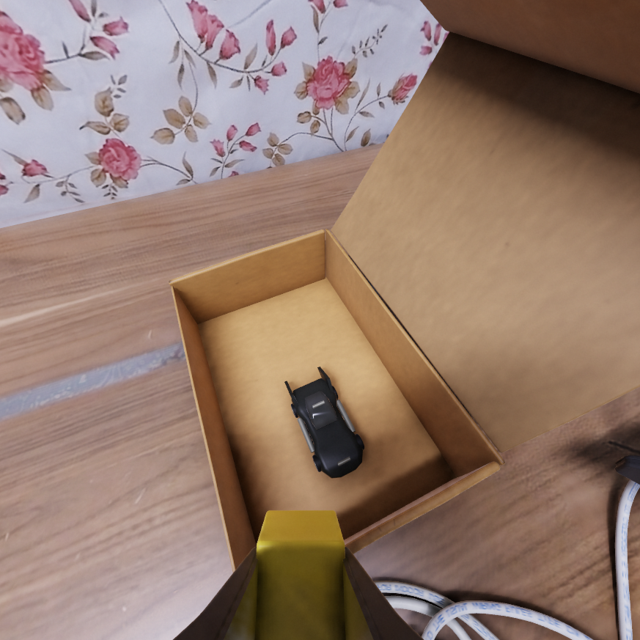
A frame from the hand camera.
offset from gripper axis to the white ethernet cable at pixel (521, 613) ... right: 11.6 cm, down: 9.8 cm
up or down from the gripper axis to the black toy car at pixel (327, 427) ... down
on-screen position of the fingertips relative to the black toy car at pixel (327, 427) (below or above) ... below
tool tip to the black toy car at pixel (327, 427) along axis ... 10.8 cm
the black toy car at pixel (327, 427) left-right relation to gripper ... right
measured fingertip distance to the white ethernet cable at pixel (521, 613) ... 15.4 cm
